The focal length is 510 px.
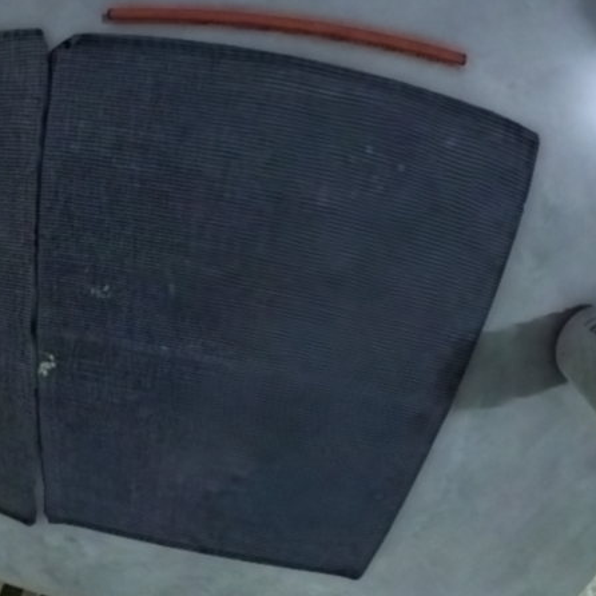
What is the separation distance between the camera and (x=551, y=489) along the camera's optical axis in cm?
43.2

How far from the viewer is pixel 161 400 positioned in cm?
38.7

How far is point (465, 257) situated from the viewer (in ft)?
1.156

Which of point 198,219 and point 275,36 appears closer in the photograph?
point 275,36

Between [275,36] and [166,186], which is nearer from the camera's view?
[275,36]

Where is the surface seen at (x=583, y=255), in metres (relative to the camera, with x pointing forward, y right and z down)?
(0.355, 0.219, -0.039)

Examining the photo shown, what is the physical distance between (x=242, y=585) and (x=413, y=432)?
0.821ft

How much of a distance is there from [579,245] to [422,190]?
0.133 meters

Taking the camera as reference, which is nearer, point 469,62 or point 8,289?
point 469,62

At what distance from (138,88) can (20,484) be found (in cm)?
37.1

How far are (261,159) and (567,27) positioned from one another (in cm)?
24.1

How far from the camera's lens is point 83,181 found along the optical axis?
1.071 feet

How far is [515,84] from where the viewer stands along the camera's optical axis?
0.313m

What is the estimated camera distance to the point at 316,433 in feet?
1.312

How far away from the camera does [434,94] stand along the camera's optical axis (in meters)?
0.314

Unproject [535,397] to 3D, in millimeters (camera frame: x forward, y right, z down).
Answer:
(396, 201, 76)

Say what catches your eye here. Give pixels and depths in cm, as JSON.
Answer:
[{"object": "red straw", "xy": [417, 47], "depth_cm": 29.8}, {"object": "dark blue cloth", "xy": [321, 223], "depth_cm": 34.3}]

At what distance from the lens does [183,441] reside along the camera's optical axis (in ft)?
1.315
